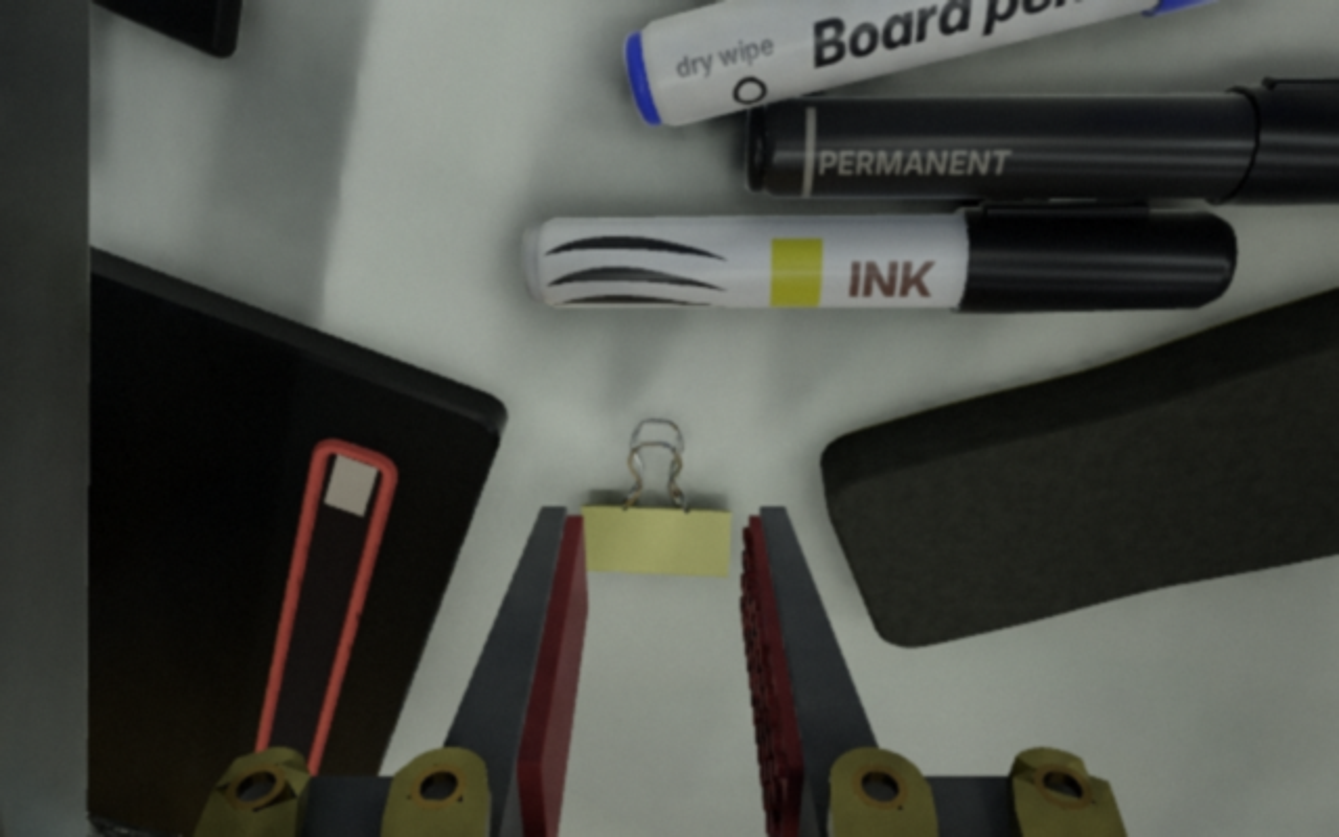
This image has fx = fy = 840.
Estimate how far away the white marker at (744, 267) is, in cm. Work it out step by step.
Real size ≈ 1.8 cm
Edge pixels: (744, 216), (744, 307)
Apparent size = 307 - 216 = 91 px
Distance = focal length * real size / apparent size = 840 * 1.8 / 91 = 16.6 cm
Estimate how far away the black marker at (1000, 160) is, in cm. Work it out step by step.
Real size ≈ 1.7 cm
Edge pixels: (1000, 96), (1001, 198)
Apparent size = sqrt((1001 - 1000)^2 + (198 - 96)^2) = 102 px
Distance = focal length * real size / apparent size = 840 * 1.7 / 102 = 14.0 cm
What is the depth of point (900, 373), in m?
0.19
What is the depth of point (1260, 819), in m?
0.28
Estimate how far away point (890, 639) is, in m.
0.21
